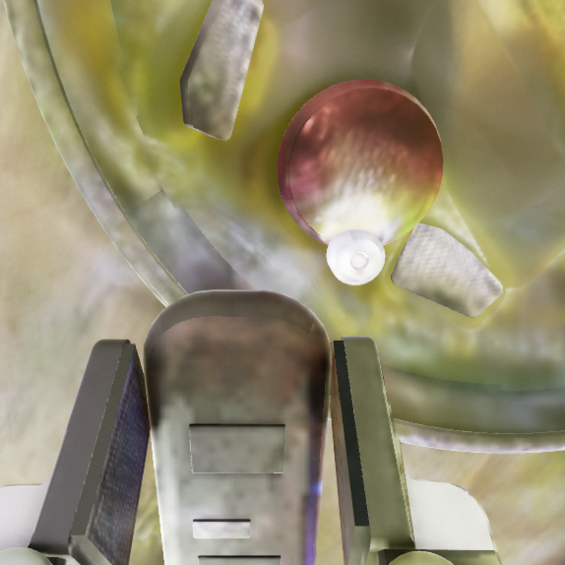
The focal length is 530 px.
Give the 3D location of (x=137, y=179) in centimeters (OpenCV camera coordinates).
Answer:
(-3.7, -2.6, 13.2)

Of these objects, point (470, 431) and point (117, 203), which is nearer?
point (117, 203)

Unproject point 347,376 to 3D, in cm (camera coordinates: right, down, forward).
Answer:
(1.1, 1.6, 9.0)

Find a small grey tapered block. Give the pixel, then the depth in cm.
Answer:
(462, 282), 17.3 cm

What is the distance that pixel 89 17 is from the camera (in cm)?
12.1

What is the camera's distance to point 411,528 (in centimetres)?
7.5

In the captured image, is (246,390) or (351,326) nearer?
(246,390)

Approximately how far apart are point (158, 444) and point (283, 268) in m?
0.07

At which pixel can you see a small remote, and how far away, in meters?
(250, 362), 0.096 meters

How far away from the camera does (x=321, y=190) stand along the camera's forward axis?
13.6 centimetres

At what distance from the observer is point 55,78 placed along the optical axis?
0.11m

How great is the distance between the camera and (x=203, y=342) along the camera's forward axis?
93mm

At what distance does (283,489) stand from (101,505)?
0.04m

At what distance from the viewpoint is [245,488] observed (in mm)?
109

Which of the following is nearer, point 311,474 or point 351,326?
point 311,474

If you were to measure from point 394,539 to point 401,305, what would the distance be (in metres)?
0.11

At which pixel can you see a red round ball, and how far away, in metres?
(368, 184), 0.136 metres

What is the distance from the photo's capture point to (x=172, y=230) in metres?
0.14

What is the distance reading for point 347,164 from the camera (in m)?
0.13

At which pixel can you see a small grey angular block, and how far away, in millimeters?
(217, 77), 138 millimeters

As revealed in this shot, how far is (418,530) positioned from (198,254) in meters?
0.09
